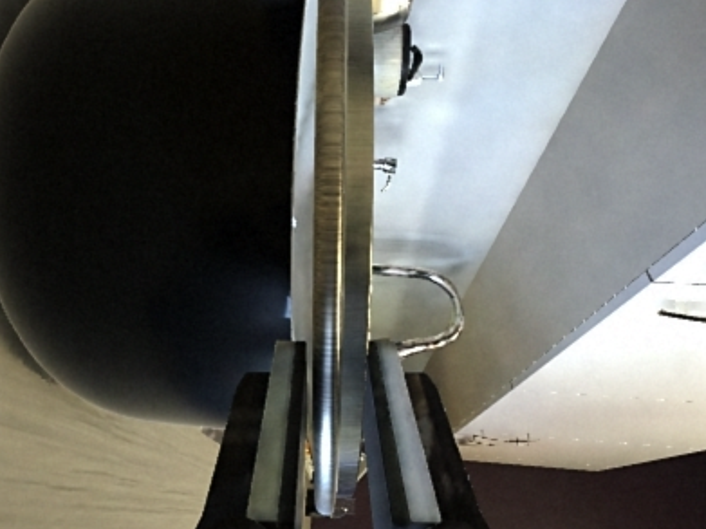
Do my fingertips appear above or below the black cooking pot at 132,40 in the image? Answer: below
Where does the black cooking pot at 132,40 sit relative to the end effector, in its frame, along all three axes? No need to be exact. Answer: left: 6 cm, up: 7 cm, forward: 5 cm
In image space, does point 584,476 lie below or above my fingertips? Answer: below
